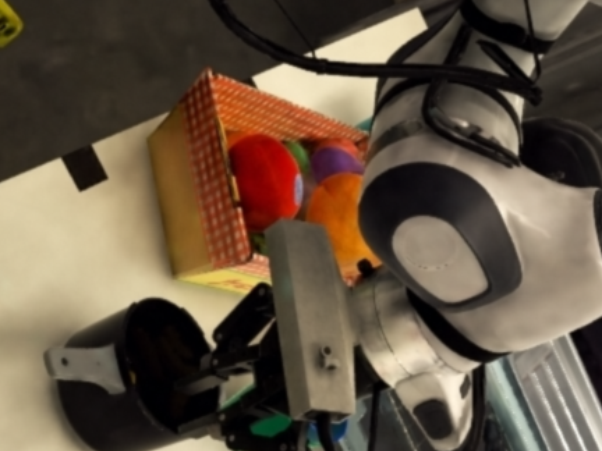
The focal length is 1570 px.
* **closer to camera (point (368,39) vs point (211,185)):** point (211,185)
* **point (120,28) rearward offset from point (190,273):** 1.55 metres
* **measured depth of point (372,315):** 1.03 metres
* **depth at point (548,377):** 1.48 metres
* **distance point (372,315) to point (211,185):** 0.36 metres
* **point (34,273) / point (120,28) distance:** 1.74 metres
* **camera range to point (34,273):** 1.23 metres
